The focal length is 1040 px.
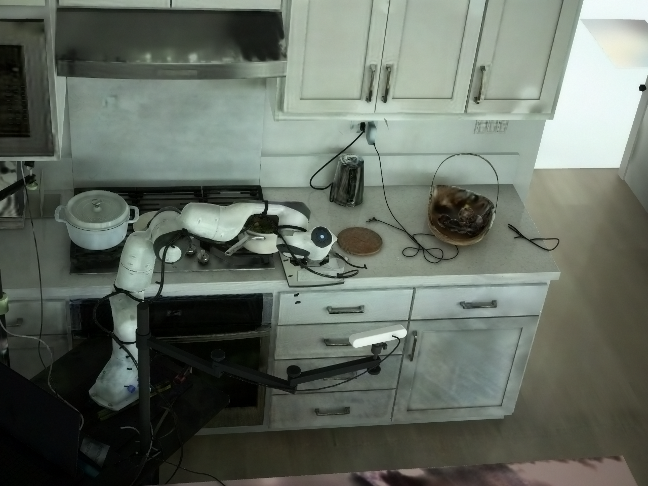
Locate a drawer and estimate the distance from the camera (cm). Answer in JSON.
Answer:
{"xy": [376, 406], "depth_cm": 444.8}

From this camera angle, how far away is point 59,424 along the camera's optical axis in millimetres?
3138

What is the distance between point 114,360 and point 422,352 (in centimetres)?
135.3

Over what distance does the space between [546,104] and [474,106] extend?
0.292 meters

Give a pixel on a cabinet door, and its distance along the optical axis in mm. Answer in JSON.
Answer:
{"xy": [519, 44], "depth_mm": 3868}

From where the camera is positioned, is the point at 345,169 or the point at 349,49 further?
the point at 345,169

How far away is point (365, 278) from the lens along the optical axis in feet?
13.073

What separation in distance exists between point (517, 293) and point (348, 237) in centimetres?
71.4

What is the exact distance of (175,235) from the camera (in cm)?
321.9

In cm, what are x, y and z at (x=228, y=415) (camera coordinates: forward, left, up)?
(432.2, 39.6, -71.5)

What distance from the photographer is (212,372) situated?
3.059 metres

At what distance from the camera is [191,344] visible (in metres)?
4.053

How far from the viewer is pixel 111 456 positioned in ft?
10.875

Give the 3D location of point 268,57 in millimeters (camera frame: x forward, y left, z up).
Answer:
(3522, 189, 627)

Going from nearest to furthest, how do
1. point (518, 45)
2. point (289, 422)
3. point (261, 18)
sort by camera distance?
point (261, 18) < point (518, 45) < point (289, 422)

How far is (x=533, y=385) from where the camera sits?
4965mm

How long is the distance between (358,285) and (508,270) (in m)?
0.606

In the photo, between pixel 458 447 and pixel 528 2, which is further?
pixel 458 447

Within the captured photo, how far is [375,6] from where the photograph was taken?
3673 millimetres
